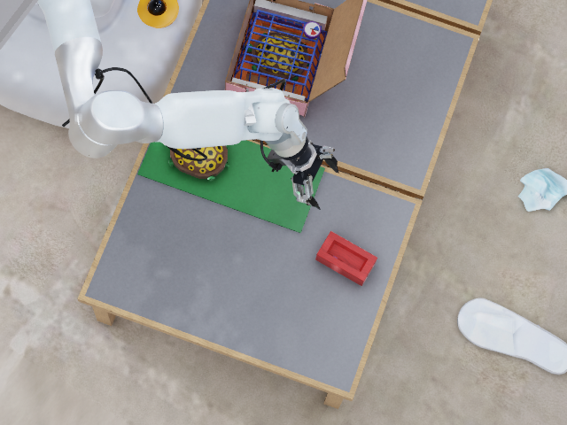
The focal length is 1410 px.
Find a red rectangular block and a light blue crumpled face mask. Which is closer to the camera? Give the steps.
Red rectangular block: pixel (339, 257), depth ~ 300.6 cm
Light blue crumpled face mask: pixel (551, 191), depth ~ 336.1 cm
Compare the depths: 300.6 < 336.1
Answer: red rectangular block
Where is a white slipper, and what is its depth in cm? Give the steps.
Position in the image: (497, 320)
Edge pixels: (507, 354), (523, 317)
Span in the image = sqrt((523 - 507)**2 + (354 - 317)**2) = 40 px
True span ~ 9.8 cm
Depth = focal length * true span / span in the image = 1410 * 9.8 / 40 = 345.5 cm
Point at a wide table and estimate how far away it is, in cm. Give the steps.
Position in the image: (224, 265)
Edge pixels: (115, 210), (385, 306)
Span in the image = sqrt((385 - 115)**2 + (306 - 210)**2) = 287 px
True span ~ 61.9 cm
Depth = focal length * true span / span in the image = 1410 * 61.9 / 287 = 304.1 cm
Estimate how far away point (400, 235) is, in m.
3.065
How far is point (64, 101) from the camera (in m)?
3.145
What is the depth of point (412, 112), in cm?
315.5
